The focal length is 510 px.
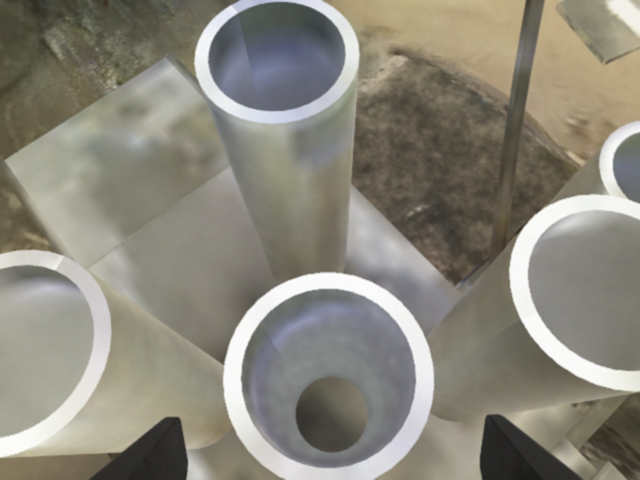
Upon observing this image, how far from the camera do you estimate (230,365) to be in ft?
0.359

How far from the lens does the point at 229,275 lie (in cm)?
29.3

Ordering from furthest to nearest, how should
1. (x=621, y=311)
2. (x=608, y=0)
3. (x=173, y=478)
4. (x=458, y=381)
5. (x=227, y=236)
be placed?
(x=608, y=0) > (x=227, y=236) > (x=458, y=381) > (x=621, y=311) > (x=173, y=478)

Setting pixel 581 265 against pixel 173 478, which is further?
pixel 581 265

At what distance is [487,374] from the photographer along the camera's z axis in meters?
0.148

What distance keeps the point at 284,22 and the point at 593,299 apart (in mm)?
126

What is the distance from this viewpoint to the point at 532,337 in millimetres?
110

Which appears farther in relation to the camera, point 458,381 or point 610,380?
point 458,381

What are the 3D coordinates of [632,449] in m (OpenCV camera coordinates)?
(0.238, 0.160, 0.388)

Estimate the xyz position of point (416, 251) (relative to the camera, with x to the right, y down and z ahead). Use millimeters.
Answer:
(56, 7, 295)

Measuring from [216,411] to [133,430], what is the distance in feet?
0.257

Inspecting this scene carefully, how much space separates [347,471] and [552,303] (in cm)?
11.0

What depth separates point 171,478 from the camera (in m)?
0.096

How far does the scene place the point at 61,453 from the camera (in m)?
0.124

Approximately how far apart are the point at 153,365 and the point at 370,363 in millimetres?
75

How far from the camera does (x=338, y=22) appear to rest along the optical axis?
0.144 m

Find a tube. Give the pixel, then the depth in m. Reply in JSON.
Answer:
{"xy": [259, 366], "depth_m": 0.132}

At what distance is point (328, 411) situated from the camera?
0.264m
